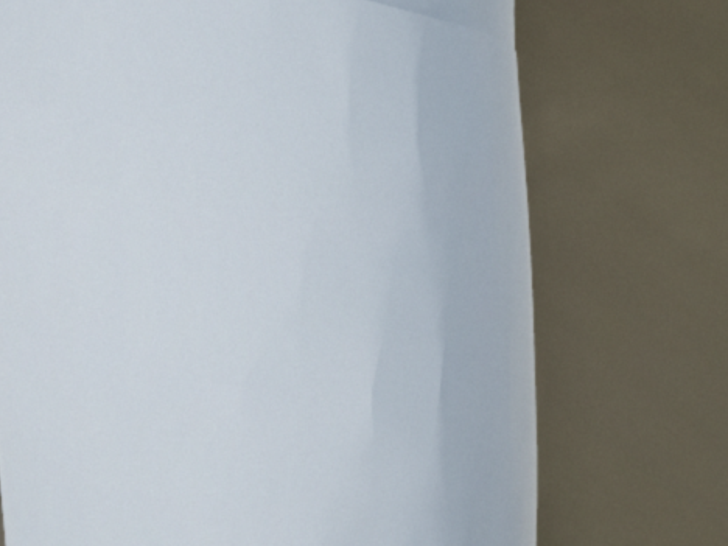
As for the spot at pixel column 654, row 490 and the spot at pixel column 280, row 42, the farther away is the spot at pixel column 654, row 490.
Subtracting the depth of the spot at pixel column 441, row 106 from that of the spot at pixel column 563, row 199 gives 84 millimetres.
The distance from the camera to the spot at pixel column 596, row 231 comes out to 182 millimetres.
The spot at pixel column 215, row 154 lies at roughly 92 millimetres from the camera.
The distance separating the spot at pixel column 563, row 199 and the spot at pixel column 654, row 490 is roughly 44 millimetres.
Measured point to point, the spot at pixel column 280, row 42 and the spot at pixel column 596, row 231 are 100 millimetres apart.
